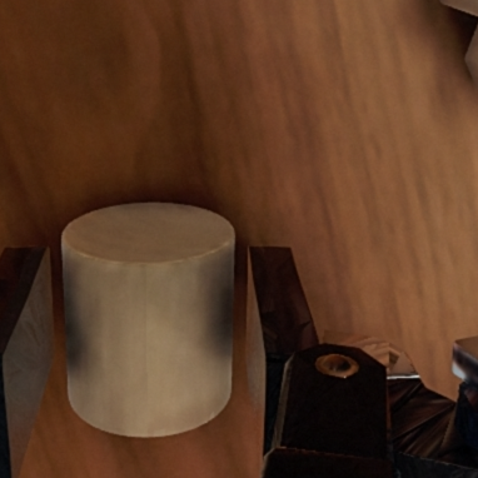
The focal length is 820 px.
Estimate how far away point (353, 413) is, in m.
0.085
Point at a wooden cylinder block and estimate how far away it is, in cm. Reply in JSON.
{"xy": [150, 318], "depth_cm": 12.4}
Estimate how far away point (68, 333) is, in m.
0.134
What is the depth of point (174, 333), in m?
0.125
